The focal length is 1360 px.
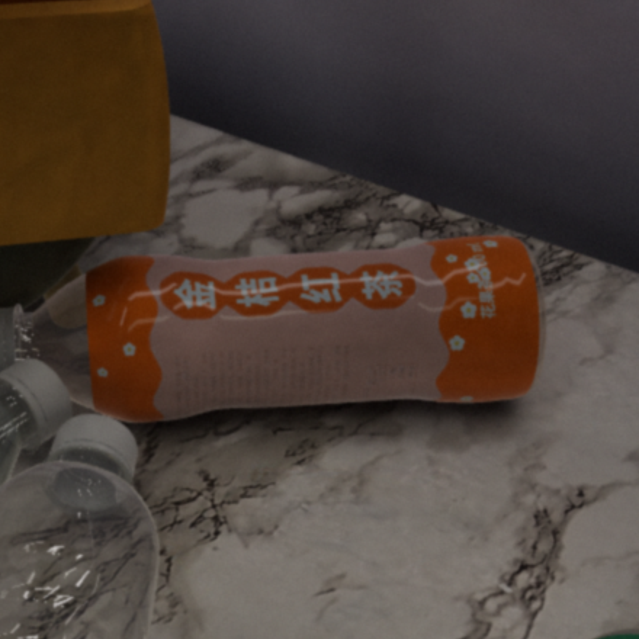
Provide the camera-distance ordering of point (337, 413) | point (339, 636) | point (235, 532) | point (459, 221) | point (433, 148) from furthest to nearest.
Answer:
point (433, 148) → point (459, 221) → point (337, 413) → point (235, 532) → point (339, 636)

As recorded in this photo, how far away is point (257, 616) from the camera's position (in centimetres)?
46.1

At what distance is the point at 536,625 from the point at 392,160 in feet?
1.177

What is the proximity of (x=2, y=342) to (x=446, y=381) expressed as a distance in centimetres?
17.0

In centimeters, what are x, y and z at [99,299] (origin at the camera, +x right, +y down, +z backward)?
(-8.2, -0.7, -50.6)

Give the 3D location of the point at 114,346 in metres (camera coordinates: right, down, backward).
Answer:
(-0.076, 0.010, -0.501)

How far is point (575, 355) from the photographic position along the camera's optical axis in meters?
0.589

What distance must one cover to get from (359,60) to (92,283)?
284mm

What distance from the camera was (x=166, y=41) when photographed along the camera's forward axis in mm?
810

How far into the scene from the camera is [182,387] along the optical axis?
1.671 ft

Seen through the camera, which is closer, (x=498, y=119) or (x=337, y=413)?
(x=337, y=413)

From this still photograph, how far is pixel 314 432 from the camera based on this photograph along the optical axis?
0.541m

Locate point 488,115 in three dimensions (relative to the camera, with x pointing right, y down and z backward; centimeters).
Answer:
(8.8, -10.6, -71.6)

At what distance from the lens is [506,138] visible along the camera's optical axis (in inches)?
28.25

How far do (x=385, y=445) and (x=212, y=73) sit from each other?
0.342m

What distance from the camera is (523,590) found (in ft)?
1.563

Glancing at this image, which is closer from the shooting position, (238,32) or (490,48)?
(490,48)

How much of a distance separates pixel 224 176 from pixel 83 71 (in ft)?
0.877

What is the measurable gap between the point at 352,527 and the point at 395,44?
319 mm

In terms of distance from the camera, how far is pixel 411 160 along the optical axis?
2.485ft

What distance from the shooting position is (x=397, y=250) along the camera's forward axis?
1.765 ft

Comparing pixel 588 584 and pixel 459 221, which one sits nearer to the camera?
pixel 588 584

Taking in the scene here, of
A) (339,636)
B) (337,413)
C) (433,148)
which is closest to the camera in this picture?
(339,636)
